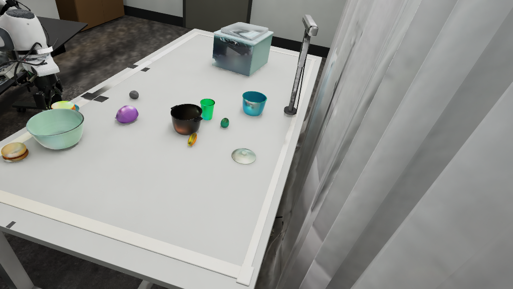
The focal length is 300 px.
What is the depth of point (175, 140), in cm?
112.4
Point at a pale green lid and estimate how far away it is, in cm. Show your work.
Pixel: (244, 153)
Edges: (231, 156), (255, 156)
Apparent size = 255 - 231 = 24 px
Real size ~ 9.0 cm
Distance = focal length * real size / apparent size = 300 * 9.0 / 24 = 112.5 cm
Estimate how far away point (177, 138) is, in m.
1.138
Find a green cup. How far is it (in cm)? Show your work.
Pixel: (207, 103)
Edges: (207, 98), (207, 120)
Apparent size = 120 - 98 = 22 px
Real size ~ 9.1 cm
Distance = focal length * real size / apparent size = 300 * 9.1 / 22 = 124.1 cm
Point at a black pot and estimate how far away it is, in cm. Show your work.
Pixel: (185, 125)
Edges: (171, 120), (202, 118)
Apparent size = sqrt((202 - 171)**2 + (120 - 118)**2) = 31 px
Real size ~ 11.6 cm
Distance = focal length * real size / apparent size = 300 * 11.6 / 31 = 112.3 cm
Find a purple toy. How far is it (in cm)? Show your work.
Pixel: (130, 111)
Edges: (119, 122), (134, 106)
Apparent size = sqrt((134 - 119)**2 + (122 - 106)**2) = 22 px
Real size ~ 8.2 cm
Distance = focal length * real size / apparent size = 300 * 8.2 / 22 = 111.8 cm
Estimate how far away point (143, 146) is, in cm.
107.0
